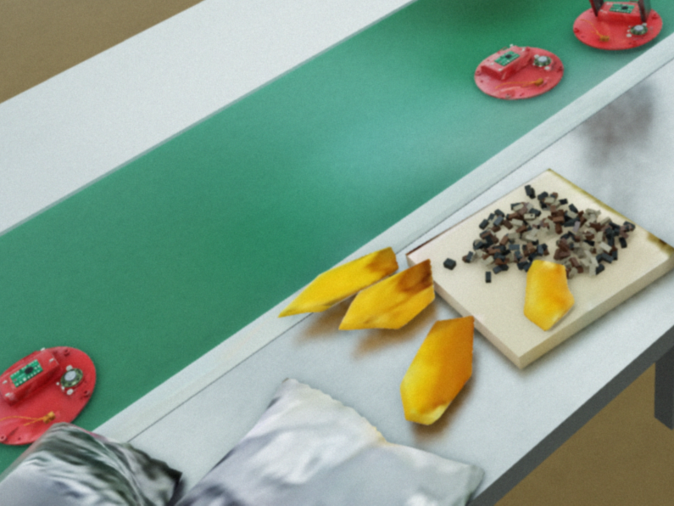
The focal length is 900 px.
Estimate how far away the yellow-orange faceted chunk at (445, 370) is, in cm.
91.6
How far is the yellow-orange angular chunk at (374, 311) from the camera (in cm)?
97.6
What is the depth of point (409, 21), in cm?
145.9
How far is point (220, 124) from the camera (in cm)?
133.3
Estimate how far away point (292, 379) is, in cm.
93.2
